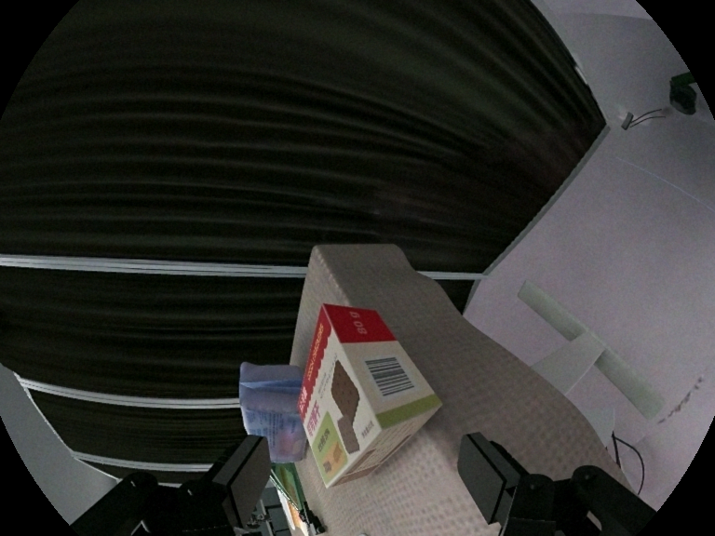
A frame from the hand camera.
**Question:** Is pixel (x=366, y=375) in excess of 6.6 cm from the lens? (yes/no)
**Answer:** yes

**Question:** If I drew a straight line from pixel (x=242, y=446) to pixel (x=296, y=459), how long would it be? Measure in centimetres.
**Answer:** approximately 43.6 cm

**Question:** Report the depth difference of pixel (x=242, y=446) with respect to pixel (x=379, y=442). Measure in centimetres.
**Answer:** approximately -5.3 cm

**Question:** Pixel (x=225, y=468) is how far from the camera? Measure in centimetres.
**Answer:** approximately 6.2 cm

